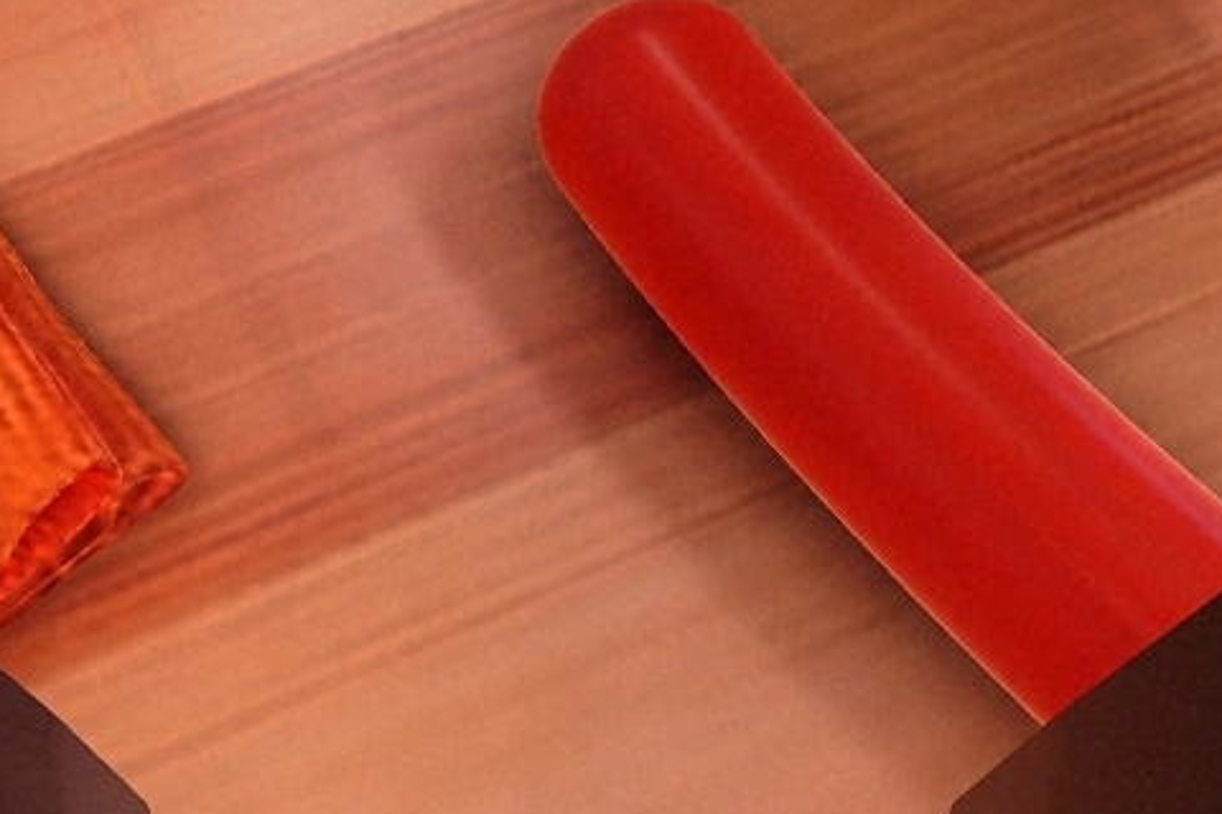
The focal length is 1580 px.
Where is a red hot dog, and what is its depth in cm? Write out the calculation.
Pixel: (1027, 560)
Endpoints: (771, 447), (957, 258)
Apparent size = √((957 - 771)² + (447 - 258)²) = 265 px
Physical size ≈ 2.5 cm
Distance from the camera = focal length × physical size / apparent size = 1580 × 2.5 / 265 = 14.9 cm
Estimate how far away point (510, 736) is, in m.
0.16
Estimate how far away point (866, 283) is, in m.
0.15
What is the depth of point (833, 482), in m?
0.15
